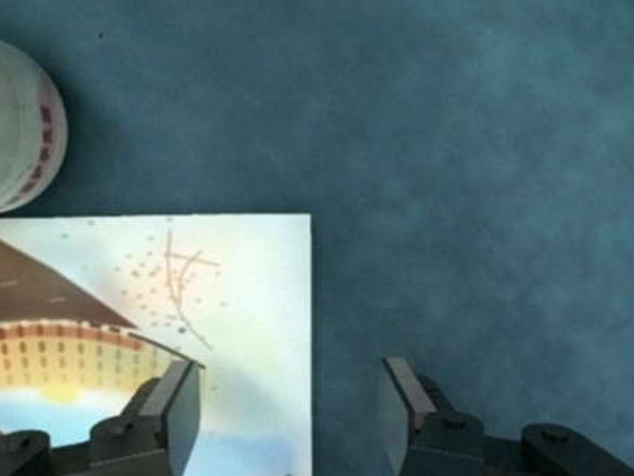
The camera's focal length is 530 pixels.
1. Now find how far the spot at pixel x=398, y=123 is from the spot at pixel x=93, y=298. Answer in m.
0.109
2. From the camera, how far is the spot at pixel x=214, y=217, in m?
0.161
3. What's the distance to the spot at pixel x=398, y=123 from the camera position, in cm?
16.3
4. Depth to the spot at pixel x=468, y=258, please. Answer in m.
0.169
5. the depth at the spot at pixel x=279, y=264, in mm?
164
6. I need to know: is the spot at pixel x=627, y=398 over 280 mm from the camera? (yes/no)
no
